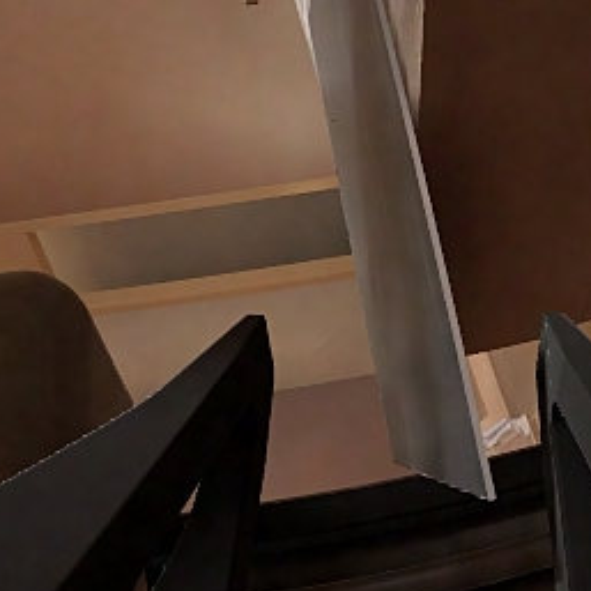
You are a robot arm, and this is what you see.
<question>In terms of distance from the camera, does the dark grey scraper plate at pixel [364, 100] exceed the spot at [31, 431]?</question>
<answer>No</answer>
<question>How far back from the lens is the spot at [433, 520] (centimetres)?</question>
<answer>27.3 cm</answer>
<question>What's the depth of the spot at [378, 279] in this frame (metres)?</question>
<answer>0.152 m</answer>
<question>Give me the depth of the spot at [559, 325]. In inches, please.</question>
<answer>4.0 in</answer>
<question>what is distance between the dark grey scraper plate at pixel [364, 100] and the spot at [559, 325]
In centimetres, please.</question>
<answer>5.7 cm</answer>
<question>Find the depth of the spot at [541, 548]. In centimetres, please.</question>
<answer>24.7 cm</answer>
